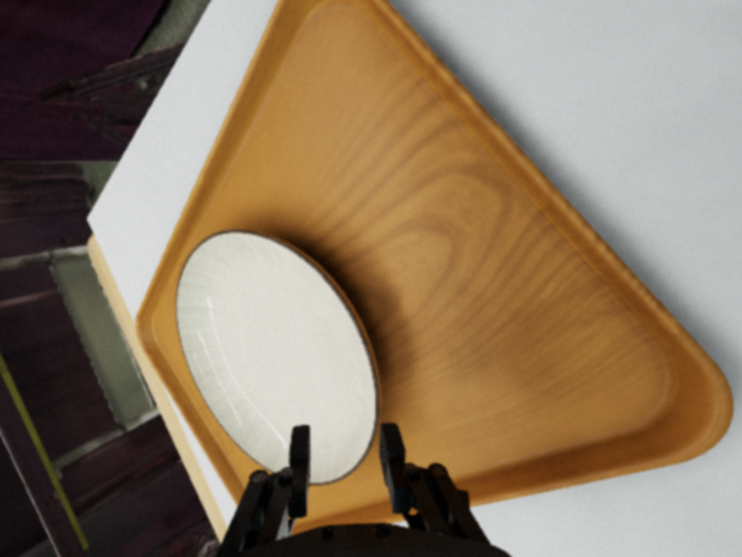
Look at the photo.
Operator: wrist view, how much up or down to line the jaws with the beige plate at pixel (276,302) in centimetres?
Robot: Looking through the wrist camera, the vertical separation between the gripper's forward line and the beige plate is 3.7 centimetres up.
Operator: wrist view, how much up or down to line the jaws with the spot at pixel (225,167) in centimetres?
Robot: Looking through the wrist camera, the vertical separation between the gripper's forward line and the spot at pixel (225,167) is 12.5 centimetres up.
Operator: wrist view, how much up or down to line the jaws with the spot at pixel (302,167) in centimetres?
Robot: Looking through the wrist camera, the vertical separation between the gripper's forward line and the spot at pixel (302,167) is 12.3 centimetres up.
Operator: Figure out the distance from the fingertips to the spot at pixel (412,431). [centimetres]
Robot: The spot at pixel (412,431) lies roughly 6.8 centimetres from the fingertips.
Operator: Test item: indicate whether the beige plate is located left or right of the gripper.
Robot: Horizontally, the beige plate is offset from the gripper to the left.
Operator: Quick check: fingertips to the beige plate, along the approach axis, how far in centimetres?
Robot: In the gripper's forward direction, the gap from the tips to the beige plate measures 9.6 centimetres.
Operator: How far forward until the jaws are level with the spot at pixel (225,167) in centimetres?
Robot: Counting only the direction the gripper points, the spot at pixel (225,167) is ahead of the jaw tips by 12.5 centimetres.
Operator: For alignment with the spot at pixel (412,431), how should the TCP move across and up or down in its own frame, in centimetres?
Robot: The sideways and vertical offset from the gripper's axis to the spot at pixel (412,431) is 4.3 centimetres right and 2.9 centimetres down.
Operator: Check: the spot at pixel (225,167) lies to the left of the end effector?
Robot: yes
